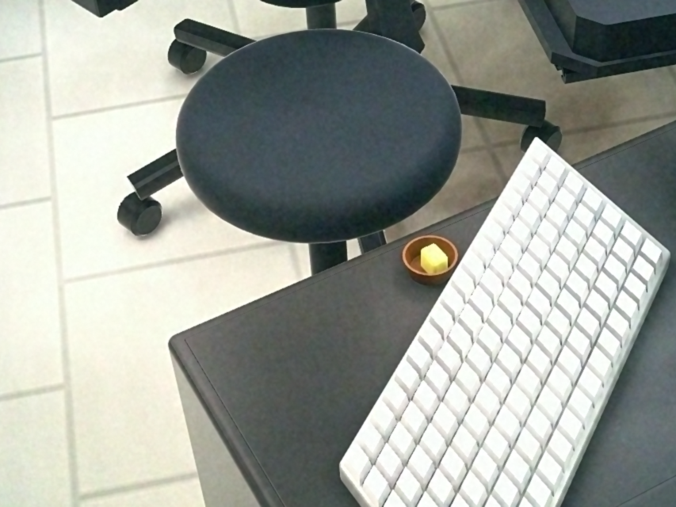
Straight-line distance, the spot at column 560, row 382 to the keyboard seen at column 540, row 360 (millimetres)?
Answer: Roughly 23 mm.
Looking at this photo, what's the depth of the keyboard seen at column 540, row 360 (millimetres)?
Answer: Roughly 870 mm.
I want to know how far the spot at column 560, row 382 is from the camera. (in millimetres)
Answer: Roughly 856 mm.
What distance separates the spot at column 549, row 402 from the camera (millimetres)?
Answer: Roughly 845 mm.
